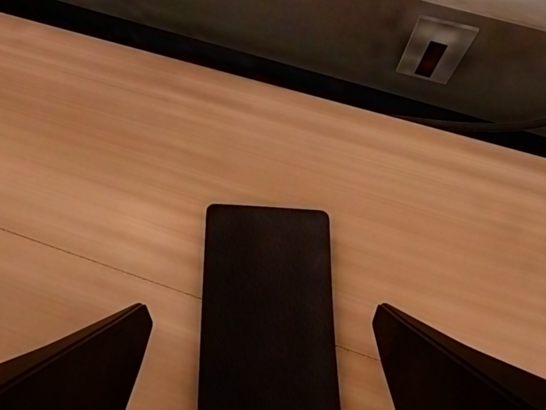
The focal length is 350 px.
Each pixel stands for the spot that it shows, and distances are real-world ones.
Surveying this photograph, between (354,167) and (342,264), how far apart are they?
5.9cm

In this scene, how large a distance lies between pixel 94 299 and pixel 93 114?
0.116m

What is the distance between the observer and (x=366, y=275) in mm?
176

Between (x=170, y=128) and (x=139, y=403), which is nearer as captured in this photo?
(x=139, y=403)

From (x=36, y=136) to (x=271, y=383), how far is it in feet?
0.639

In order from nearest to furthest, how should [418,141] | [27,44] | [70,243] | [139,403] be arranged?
1. [139,403]
2. [70,243]
3. [418,141]
4. [27,44]

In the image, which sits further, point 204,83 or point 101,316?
point 204,83

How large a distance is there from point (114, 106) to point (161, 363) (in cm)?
15.6

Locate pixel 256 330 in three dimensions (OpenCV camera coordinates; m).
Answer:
(-0.007, 0.050, 0.139)

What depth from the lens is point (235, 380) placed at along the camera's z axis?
131 mm

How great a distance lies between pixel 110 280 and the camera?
0.569ft

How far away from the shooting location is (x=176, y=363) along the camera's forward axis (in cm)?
15.8

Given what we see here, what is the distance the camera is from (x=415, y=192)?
197 mm

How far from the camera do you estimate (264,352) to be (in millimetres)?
135

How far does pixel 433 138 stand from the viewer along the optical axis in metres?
0.213

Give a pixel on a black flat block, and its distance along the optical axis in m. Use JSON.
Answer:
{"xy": [248, 347], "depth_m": 0.136}

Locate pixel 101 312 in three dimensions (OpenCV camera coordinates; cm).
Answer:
(-8.3, 5.2, 16.7)

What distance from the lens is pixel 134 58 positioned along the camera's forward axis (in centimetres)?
23.6
